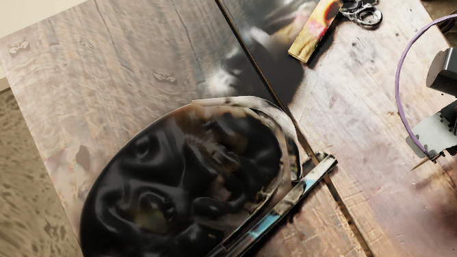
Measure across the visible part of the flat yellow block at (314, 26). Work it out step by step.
Actual span ≈ 4.1 cm
Edges: (306, 21), (324, 33)
Span in the image = √((324 - 306)² + (33 - 21)²) = 22 px
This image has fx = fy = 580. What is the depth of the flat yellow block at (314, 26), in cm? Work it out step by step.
Distance = focal length · actual span / span in the image = 580 · 4.1 / 22 = 108.1 cm
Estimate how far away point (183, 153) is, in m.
1.01
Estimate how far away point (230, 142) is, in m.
1.01
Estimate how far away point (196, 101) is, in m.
1.04
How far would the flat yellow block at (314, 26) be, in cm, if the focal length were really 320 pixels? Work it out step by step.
Distance = focal length · actual span / span in the image = 320 · 4.1 / 22 = 59.6 cm
